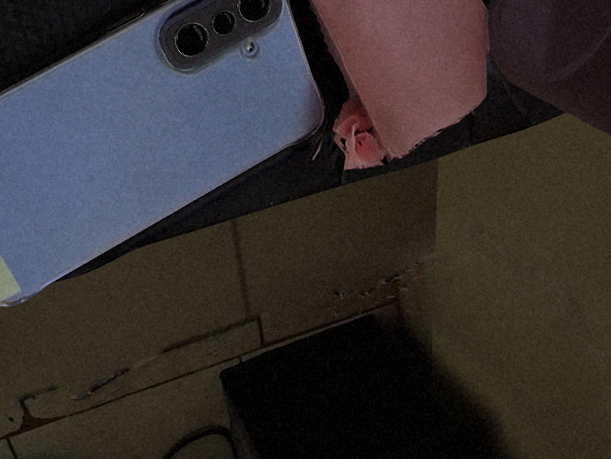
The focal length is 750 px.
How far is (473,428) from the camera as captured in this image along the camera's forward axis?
48.65 inches

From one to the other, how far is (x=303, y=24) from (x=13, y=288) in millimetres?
172

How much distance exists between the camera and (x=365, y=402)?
132.4 cm

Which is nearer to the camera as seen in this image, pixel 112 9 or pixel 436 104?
pixel 112 9

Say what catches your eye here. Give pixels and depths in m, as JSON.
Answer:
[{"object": "small pink rosette", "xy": [358, 149], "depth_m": 0.341}, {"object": "black cable", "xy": [172, 451], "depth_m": 1.431}]

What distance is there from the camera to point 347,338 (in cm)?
145.6

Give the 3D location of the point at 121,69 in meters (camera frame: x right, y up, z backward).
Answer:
(-0.073, 0.063, -0.296)

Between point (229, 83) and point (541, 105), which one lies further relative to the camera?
point (541, 105)

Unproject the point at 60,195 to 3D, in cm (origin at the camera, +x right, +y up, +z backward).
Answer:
(-10.2, 1.4, -31.2)

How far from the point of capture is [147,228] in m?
0.35

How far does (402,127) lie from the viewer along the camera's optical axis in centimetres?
32.5

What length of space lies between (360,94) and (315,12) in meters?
0.04

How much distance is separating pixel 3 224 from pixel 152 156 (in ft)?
0.22

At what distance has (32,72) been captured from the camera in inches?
11.18

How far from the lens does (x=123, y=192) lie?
1.061 ft

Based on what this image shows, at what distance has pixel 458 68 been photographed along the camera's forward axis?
317 mm

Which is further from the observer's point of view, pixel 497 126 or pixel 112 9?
pixel 497 126

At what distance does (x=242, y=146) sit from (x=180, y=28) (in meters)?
0.06
